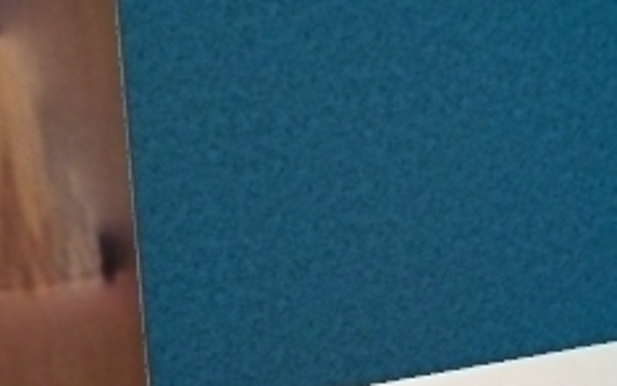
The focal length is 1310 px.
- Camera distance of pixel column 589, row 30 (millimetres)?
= 894
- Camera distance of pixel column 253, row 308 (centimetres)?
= 90.9
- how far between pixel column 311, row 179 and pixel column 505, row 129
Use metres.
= 0.139
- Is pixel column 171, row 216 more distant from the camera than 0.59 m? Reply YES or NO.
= YES.
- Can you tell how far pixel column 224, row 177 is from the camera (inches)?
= 33.9
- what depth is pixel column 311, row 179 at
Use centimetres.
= 88.0
